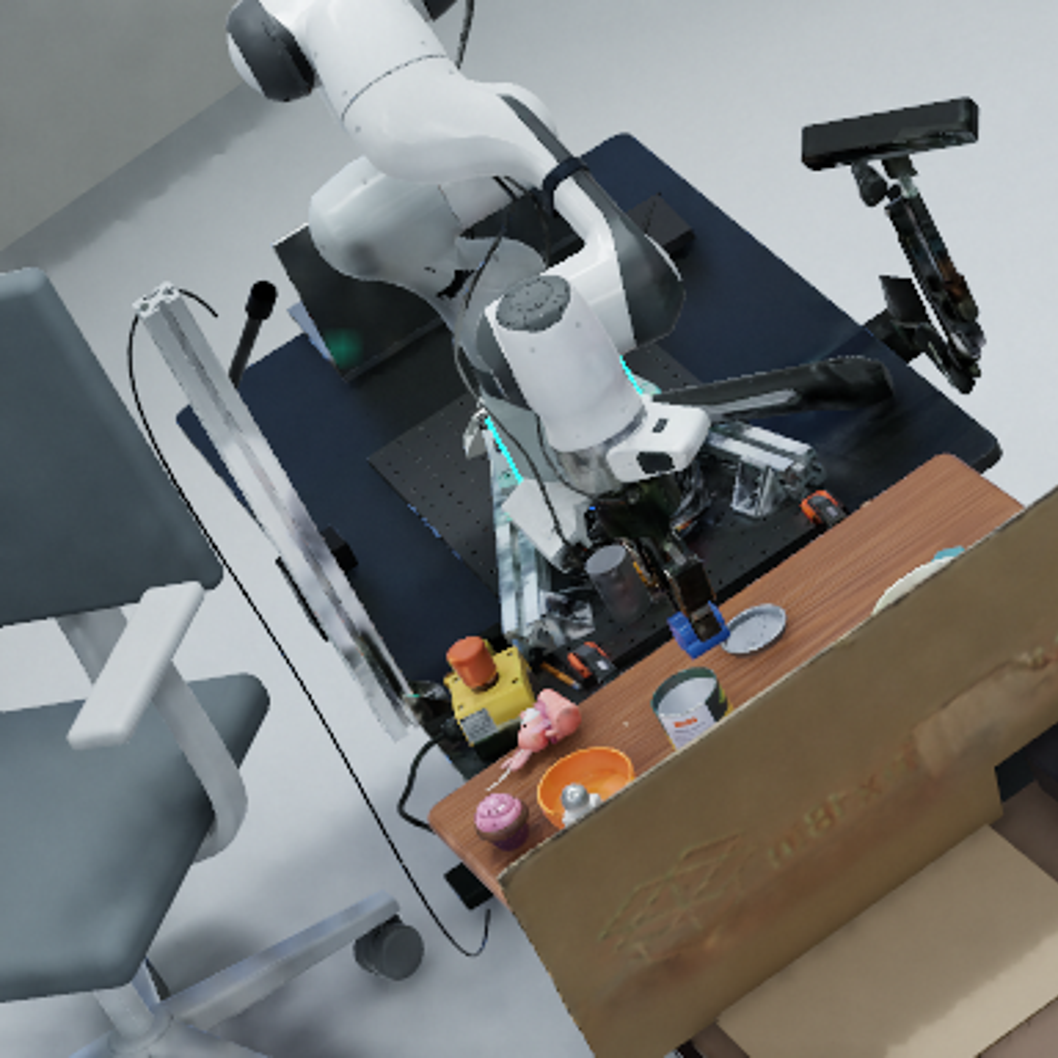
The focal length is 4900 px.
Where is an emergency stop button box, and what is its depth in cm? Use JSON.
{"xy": [491, 687], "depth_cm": 459.7}
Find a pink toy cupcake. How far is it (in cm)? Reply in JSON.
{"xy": [497, 811], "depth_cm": 436.7}
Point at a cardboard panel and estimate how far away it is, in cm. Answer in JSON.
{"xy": [805, 932], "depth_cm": 429.0}
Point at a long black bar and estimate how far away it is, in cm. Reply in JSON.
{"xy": [855, 373], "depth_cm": 479.0}
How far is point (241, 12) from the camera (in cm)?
437.9
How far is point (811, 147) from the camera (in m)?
4.629
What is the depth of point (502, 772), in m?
4.496
